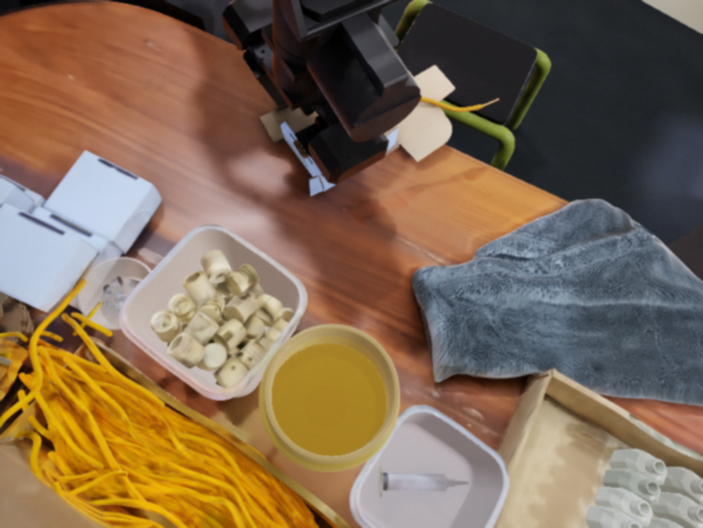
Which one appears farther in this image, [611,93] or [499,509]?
[611,93]

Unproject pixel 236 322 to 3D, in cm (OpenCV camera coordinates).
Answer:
(-9.6, 4.8, 45.5)

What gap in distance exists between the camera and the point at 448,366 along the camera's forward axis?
46.6 cm

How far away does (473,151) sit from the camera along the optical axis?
1166mm

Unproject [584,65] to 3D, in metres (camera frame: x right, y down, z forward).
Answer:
(0.547, -0.465, 1.281)

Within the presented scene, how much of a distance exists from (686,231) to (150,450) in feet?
3.753

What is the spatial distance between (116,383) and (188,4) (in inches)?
17.16

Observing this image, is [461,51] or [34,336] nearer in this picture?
[34,336]

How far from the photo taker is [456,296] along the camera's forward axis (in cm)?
49.5

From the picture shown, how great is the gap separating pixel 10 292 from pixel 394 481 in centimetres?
33.7

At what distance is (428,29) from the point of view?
91.3 cm

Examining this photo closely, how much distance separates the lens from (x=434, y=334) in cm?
46.8

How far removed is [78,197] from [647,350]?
1.750ft

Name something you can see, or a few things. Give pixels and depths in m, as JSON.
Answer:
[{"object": "grey towel", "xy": [577, 274], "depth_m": 0.505}, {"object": "white box", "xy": [96, 181], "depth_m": 0.495}]

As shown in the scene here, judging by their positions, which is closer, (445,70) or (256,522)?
(256,522)

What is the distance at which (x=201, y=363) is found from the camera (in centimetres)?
43.7

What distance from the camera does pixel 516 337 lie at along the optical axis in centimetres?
48.9

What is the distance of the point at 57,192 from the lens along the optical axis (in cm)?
49.0
